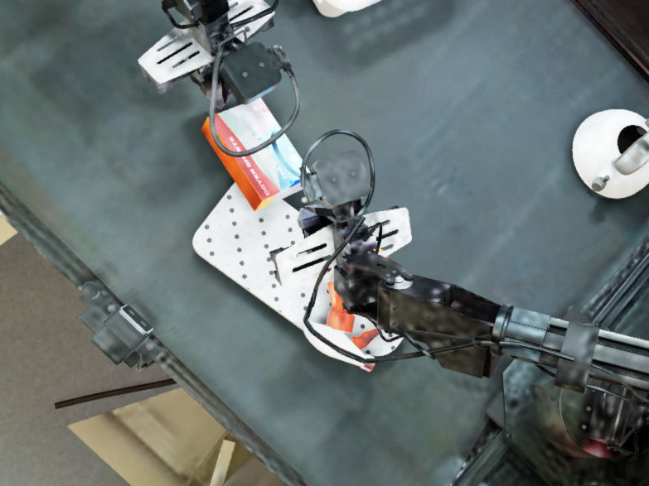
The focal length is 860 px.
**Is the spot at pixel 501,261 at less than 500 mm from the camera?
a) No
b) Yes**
a)

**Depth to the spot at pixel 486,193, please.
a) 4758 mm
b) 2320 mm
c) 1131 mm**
c)

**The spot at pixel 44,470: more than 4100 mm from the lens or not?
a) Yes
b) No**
b)

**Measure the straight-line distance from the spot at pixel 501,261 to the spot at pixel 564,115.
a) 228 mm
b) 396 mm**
a)

